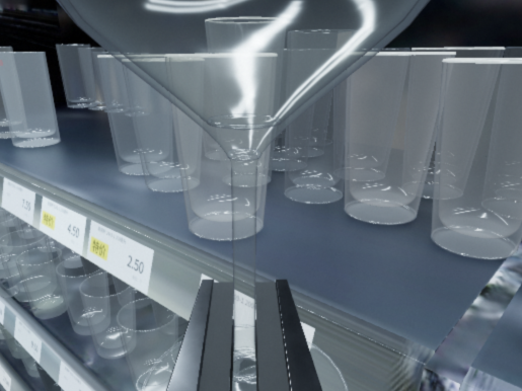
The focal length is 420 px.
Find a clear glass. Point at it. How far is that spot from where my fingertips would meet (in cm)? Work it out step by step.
Where the fingertips would meet: pixel (244, 308), depth: about 15.9 cm
Clear glass: pixel (476, 152), depth: about 26.2 cm
Ahead = object depth - fingertip depth = 26.2 - 15.9 = 10.3 cm
Right of the fingertips: about 14.4 cm
Down from the fingertips: about -7.7 cm
Total distance = sqrt(ahead^2 + right^2 + down^2) = sqrt(10.3^2 + 14.4^2 + (-7.7)^2) = 19.3 cm
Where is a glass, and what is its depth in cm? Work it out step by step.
Location: (27, 110)
Edges: (18, 51), (35, 146)
Apparent size = sqrt((35 - 18)^2 + (146 - 51)^2) = 97 px
Real size: about 13.2 cm
Distance from the camera = focal length * real size / apparent size = 420 * 13.2 / 97 = 57.2 cm
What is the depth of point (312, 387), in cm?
10.6
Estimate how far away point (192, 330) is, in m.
0.13
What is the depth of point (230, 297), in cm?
14.7
